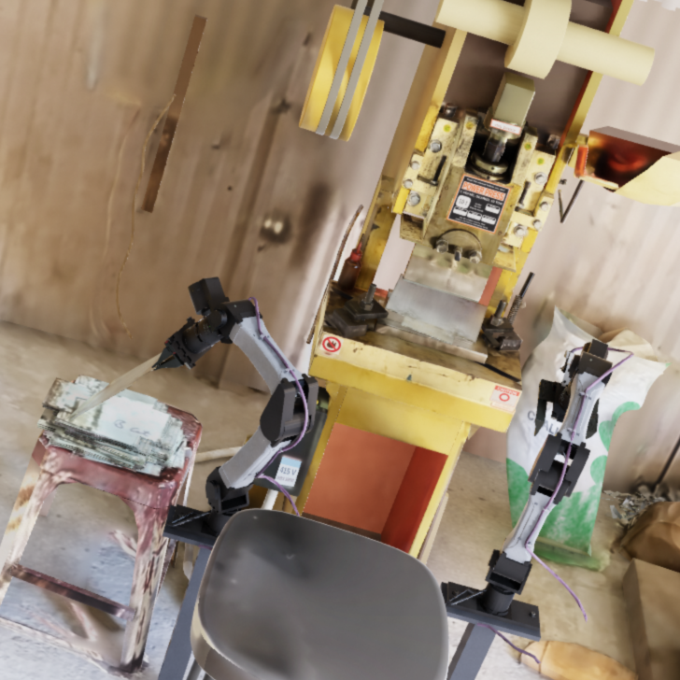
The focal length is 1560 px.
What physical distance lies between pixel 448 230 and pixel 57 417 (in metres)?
0.953

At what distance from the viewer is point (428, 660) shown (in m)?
2.815

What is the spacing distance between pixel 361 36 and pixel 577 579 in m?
1.867

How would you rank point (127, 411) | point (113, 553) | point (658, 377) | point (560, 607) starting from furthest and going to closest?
point (658, 377) > point (560, 607) > point (113, 553) > point (127, 411)

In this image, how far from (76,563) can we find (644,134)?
190.9 centimetres

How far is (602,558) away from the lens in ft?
15.017

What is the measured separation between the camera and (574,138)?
3.290m

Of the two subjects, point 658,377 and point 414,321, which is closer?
point 414,321

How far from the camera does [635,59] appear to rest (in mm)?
3150

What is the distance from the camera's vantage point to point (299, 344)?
15.419 ft

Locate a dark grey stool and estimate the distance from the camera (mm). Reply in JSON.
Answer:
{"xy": [275, 616], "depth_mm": 2789}

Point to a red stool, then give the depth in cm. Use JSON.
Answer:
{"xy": [37, 488], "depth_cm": 345.5}

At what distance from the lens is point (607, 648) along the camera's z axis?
166.25 inches

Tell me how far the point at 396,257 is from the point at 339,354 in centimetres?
117.0

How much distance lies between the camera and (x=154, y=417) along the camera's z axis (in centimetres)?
354.7

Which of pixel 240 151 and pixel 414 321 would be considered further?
pixel 240 151

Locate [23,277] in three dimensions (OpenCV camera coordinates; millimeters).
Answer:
(-939, -185, 4620)

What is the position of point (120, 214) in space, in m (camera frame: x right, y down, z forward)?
(-0.633, -0.363, 4.505)

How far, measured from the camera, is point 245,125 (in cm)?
435.6
